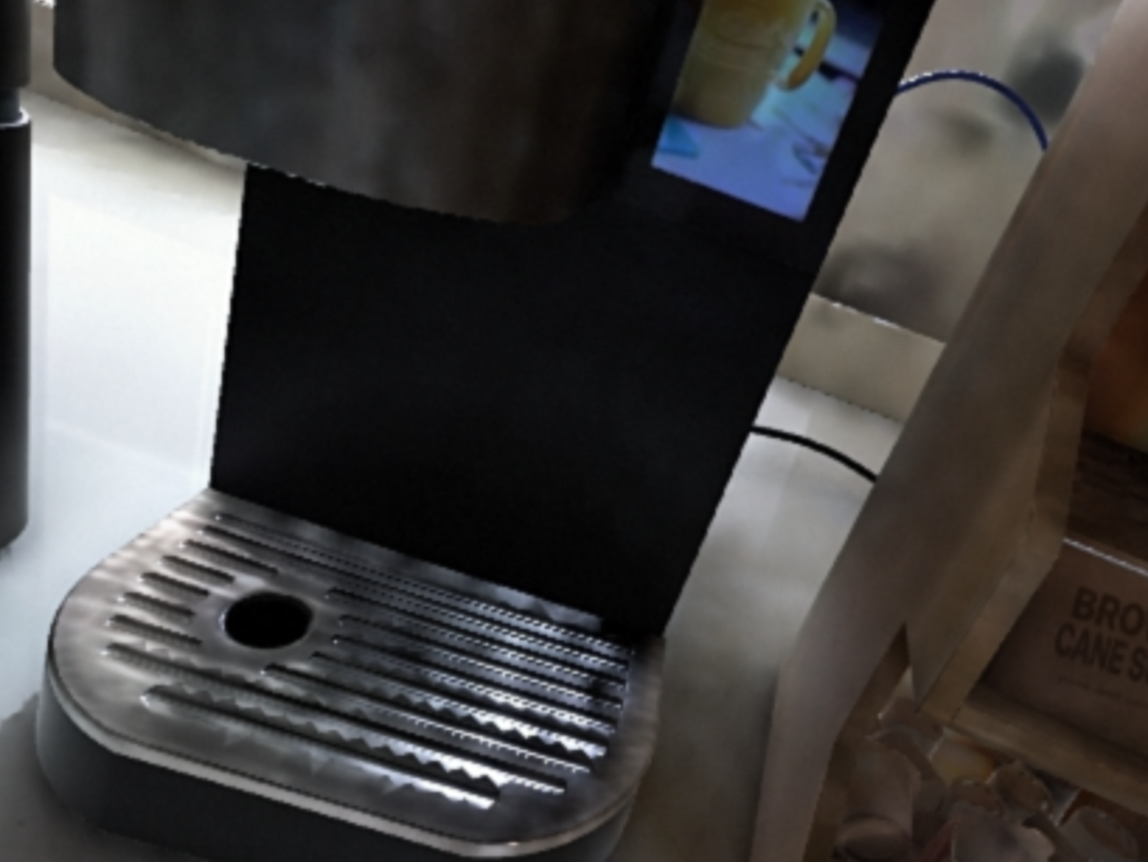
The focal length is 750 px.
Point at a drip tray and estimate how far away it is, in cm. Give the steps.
Position in the image: (366, 672)
Opposite edges: (70, 590), (642, 778)
Apparent span = √((642 - 70)² + (778 - 590)²) = 602 px
Physical span ≈ 19.6 cm
Distance from the camera = focal length × physical span / apparent span = 750 × 19.6 / 602 = 24.4 cm
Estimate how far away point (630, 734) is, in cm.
26.9
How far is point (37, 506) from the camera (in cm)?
32.1
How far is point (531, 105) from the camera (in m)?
0.16
